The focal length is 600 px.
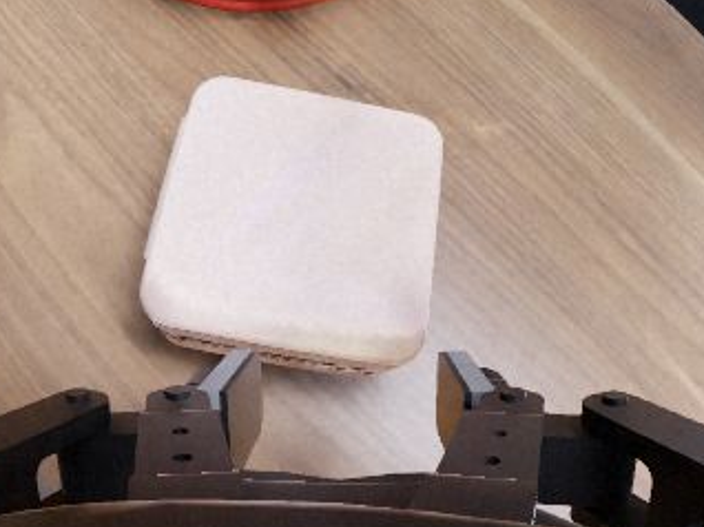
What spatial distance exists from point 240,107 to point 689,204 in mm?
249

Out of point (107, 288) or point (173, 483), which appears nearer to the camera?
point (173, 483)

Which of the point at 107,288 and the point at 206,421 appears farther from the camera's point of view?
the point at 107,288

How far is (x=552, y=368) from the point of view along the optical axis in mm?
259

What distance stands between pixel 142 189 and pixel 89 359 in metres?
0.077

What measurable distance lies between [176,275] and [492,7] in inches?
9.37

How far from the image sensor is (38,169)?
0.800ft

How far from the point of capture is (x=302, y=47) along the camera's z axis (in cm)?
28.4

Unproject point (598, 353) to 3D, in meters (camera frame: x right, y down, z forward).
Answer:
(0.116, 0.044, 0.265)

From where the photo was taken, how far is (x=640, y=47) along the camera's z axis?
328 mm

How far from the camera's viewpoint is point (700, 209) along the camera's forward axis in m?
0.300

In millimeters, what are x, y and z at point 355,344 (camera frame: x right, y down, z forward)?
(1, 27, 197)

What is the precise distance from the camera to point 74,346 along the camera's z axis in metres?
0.227

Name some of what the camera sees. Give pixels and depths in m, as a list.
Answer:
- pale pink box (317, 284): 0.199 m

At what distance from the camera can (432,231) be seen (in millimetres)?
214

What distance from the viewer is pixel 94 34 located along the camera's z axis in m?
0.267

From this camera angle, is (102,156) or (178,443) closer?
(178,443)

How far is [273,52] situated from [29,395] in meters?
0.195
